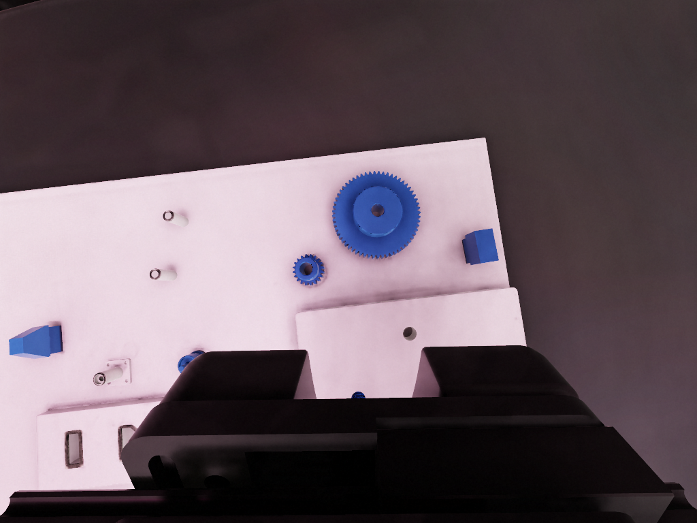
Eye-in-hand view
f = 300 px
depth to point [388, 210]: 19.8 cm
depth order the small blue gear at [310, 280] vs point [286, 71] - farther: point [286, 71]
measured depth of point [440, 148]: 22.2 cm
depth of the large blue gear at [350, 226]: 20.8 cm
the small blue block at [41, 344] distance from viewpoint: 19.7 cm
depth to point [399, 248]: 20.6 cm
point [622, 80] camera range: 23.2 cm
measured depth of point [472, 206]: 21.8 cm
